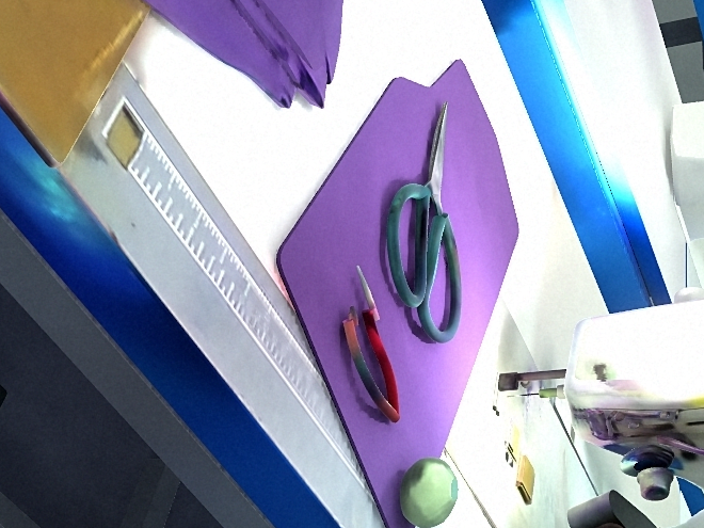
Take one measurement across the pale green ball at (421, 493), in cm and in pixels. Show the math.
Physical size ≈ 3.5 cm
Opposite edges: (400, 493), (458, 493)
Apparent size = 458 - 400 = 58 px
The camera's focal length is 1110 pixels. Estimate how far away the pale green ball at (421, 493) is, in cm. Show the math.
Depth = focal length × physical size / apparent size = 1110 × 3.5 / 58 = 67.0 cm
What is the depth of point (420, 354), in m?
0.714
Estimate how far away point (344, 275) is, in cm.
62.9
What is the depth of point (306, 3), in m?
0.609
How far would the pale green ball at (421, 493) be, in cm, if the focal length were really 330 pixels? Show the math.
Depth = focal length × physical size / apparent size = 330 × 3.5 / 58 = 19.9 cm
